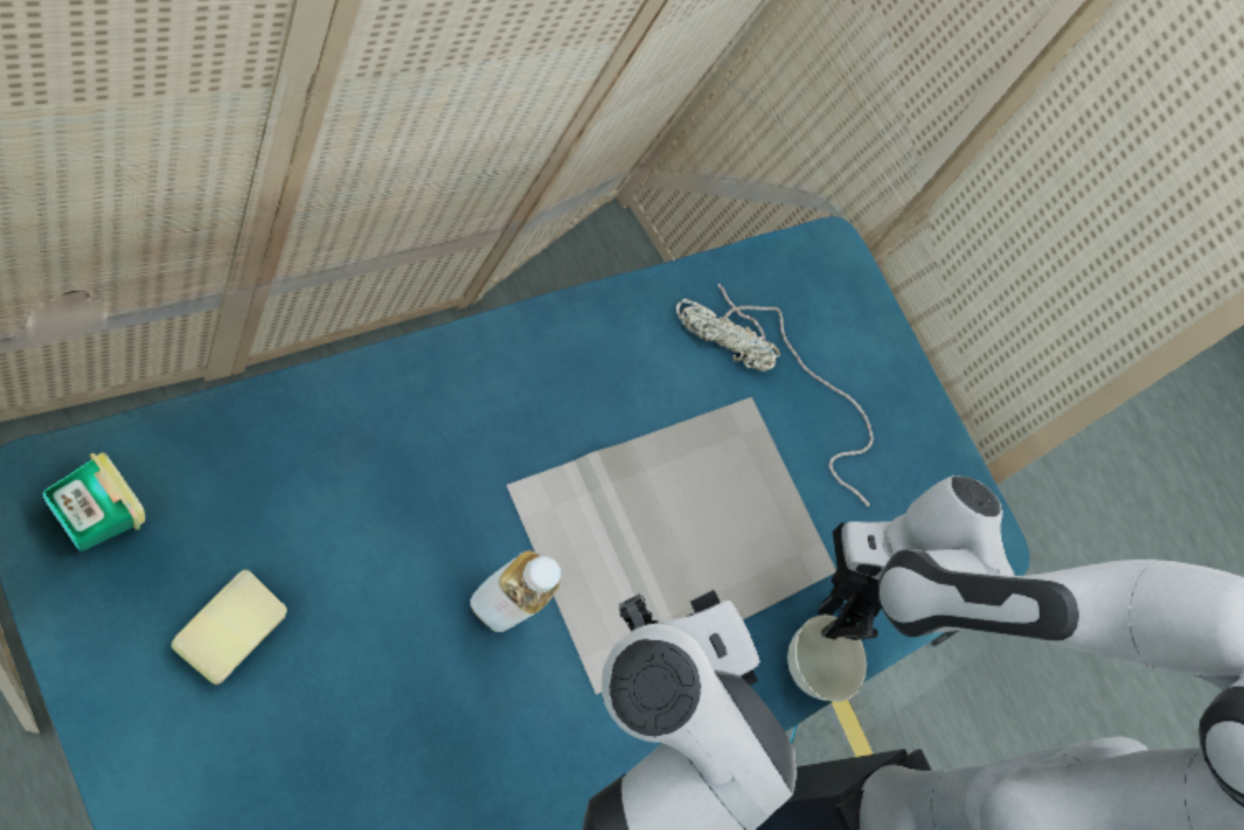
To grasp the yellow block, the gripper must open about 0.07 metres.
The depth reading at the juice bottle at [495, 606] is 1.31 metres.
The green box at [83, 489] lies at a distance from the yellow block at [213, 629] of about 0.21 metres.
